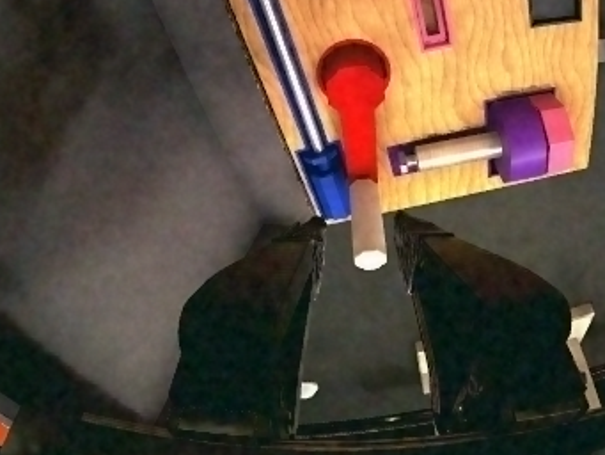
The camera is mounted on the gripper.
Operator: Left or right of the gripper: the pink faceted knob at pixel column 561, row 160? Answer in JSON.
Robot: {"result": "right"}
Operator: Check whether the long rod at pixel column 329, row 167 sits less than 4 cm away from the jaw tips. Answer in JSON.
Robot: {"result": false}
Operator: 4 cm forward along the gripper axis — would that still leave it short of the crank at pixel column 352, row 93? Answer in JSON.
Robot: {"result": true}
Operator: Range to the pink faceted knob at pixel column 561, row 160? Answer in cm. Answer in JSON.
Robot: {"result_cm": 18.3}
